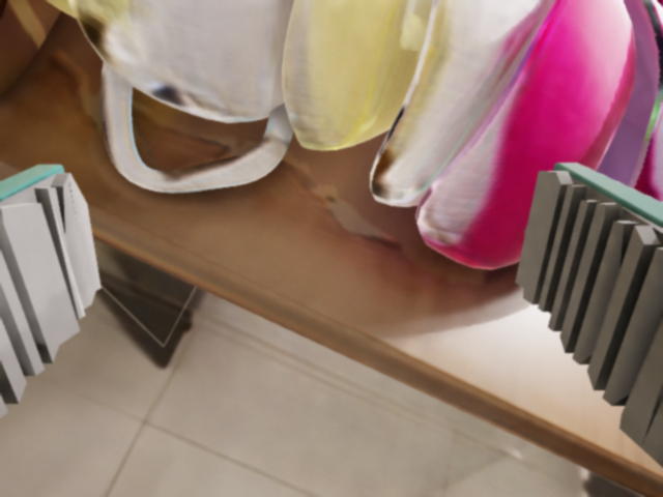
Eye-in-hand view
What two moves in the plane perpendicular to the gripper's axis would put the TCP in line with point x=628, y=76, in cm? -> Right 11.3cm and up 1.8cm.
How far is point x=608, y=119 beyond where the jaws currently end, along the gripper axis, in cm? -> 8.0cm.
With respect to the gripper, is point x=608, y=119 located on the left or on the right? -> Right.
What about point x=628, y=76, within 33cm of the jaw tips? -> Yes.
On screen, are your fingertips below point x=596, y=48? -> Yes.
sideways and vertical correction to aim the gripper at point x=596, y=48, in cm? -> Right 9.0cm and up 2.8cm.
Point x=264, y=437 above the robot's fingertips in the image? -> No.
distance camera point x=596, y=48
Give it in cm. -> 14.2cm.
